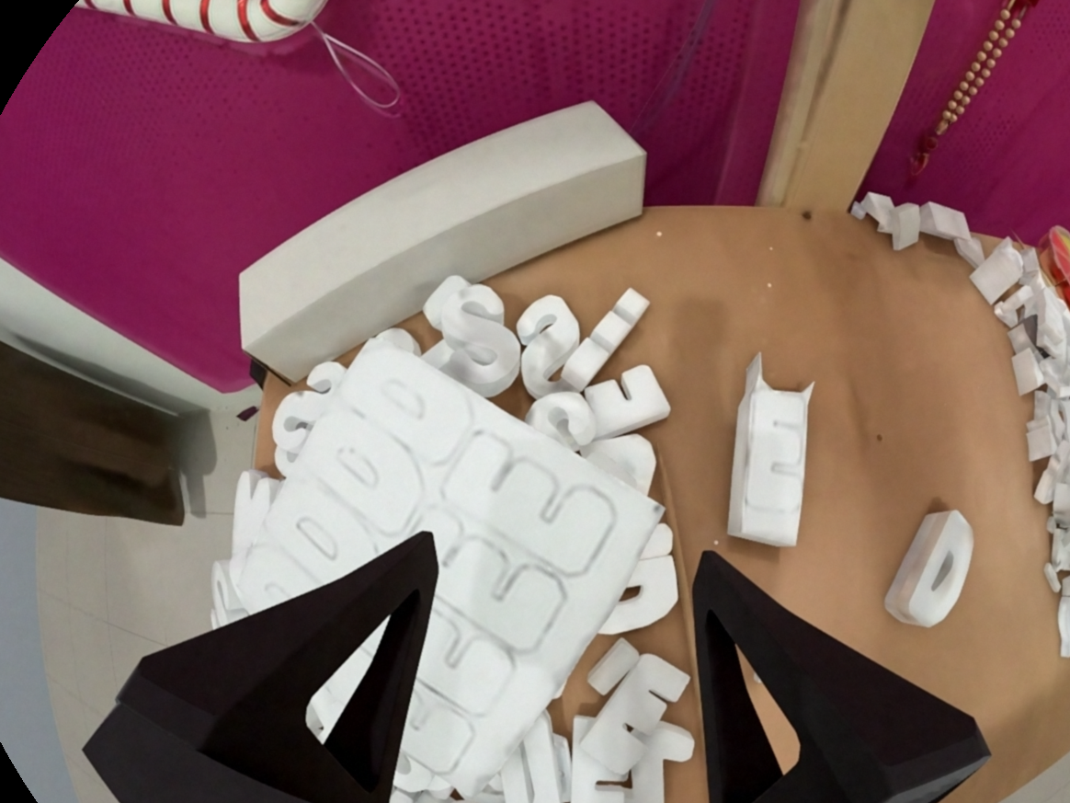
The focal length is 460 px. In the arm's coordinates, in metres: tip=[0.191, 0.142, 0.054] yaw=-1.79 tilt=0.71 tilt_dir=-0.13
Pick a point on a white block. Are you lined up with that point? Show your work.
White block: at (757, 487)
Spot straight below the gripper: (578, 556)
Gap right in the picture: about 0.083 m
Gap up in the picture: about 0.035 m
Picture right, in the arm's axes = (cos(yaw), sin(yaw)) = (cos(-1.79), sin(-1.79)) = (-0.217, -0.976)
Picture up, in the arm's axes = (-sin(yaw), cos(yaw)) = (0.976, -0.217)
Move = gap right * picture right + gap up * picture up = 0.083 * (-0.217, -0.976) + 0.035 * (0.976, -0.217) = (0.016, -0.089) m
Target = tip + move = (0.191, 0.142) + (0.016, -0.089) = (0.207, 0.053) m
Distance to move = sqrt(0.016^2 + (-0.089)^2) = 0.090 m
Lined up (within 0.02 m)? 0.090 >= 0.02, so no
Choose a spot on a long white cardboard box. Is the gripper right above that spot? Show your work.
Long white cardboard box: at (330, 262)
Spot straight below the gripper: (578, 556)
Gap right in the picture: about -0.158 m
Gap up in the picture: about 0.144 m
Picture right, in the arm's axes = (cos(yaw), sin(yaw)) = (cos(-1.79), sin(-1.79)) = (-0.217, -0.976)
Picture up, in the arm's axes = (-sin(yaw), cos(yaw)) = (0.976, -0.217)
Move = gap right * picture right + gap up * picture up = -0.158 * (-0.217, -0.976) + 0.144 * (0.976, -0.217) = (0.175, 0.123) m
Target = tip + move = (0.191, 0.142) + (0.175, 0.123) = (0.366, 0.265) m
Distance to move = sqrt(0.175^2 + 0.123^2) = 0.214 m
Lined up (within 0.02 m)? 0.214 >= 0.02, so no
